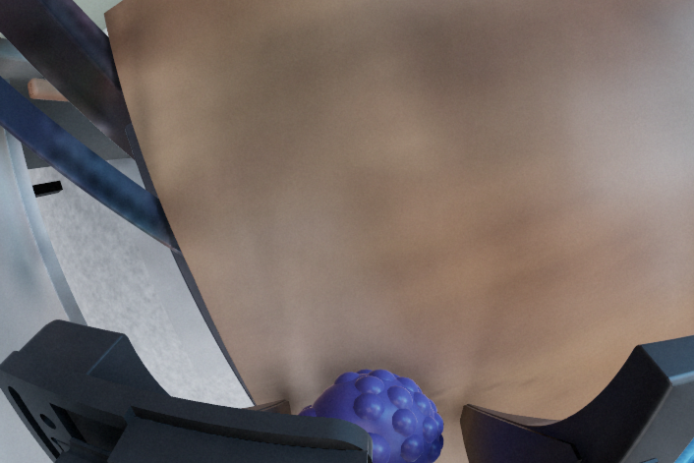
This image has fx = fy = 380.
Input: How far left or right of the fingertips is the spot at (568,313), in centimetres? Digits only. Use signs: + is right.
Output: 8.0
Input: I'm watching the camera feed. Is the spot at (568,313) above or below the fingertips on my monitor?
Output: above
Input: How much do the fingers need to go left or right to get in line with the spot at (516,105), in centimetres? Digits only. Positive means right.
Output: 5.0
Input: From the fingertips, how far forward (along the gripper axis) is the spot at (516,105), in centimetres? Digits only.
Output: 2.5
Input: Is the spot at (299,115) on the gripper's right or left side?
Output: left
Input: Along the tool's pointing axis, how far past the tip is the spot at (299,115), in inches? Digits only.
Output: 0.9
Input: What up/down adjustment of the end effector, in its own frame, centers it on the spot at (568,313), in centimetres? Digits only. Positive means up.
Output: 4.2
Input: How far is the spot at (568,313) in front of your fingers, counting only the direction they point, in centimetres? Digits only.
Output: 1.1
